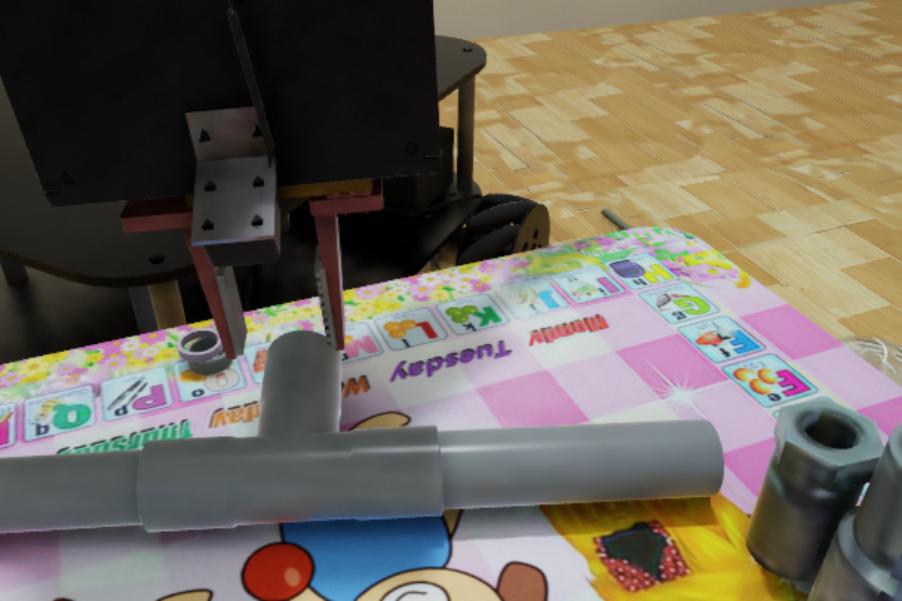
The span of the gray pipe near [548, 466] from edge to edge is 32 mm.
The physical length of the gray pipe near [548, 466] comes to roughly 115 mm.
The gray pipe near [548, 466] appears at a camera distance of 329 mm.
